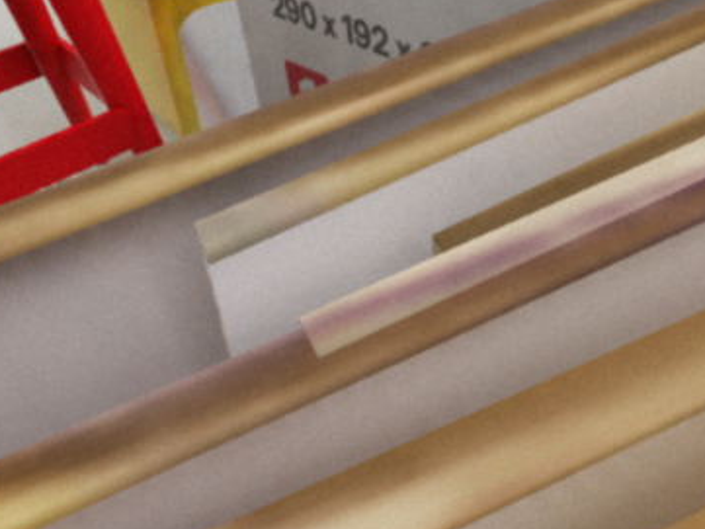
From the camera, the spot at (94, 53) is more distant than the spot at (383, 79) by 0.737 m.
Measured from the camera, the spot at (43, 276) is 0.106 m away.
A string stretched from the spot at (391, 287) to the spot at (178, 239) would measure 0.048 m.
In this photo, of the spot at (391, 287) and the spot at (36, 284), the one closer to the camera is the spot at (391, 287).
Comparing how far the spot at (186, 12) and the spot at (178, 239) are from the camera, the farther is the spot at (186, 12).
